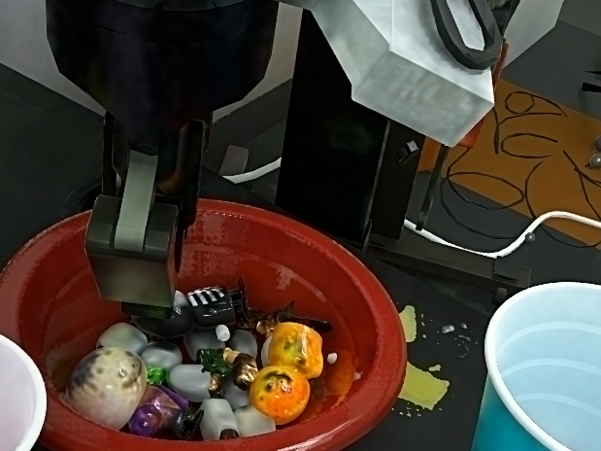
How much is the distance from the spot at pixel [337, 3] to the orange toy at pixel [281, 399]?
around 0.19 m
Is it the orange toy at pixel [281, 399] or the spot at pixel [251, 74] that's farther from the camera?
the orange toy at pixel [281, 399]
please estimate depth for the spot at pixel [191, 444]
around 0.33 m
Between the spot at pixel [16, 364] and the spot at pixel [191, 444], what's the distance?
around 0.07 m
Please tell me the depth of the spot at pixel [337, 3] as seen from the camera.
around 0.26 m
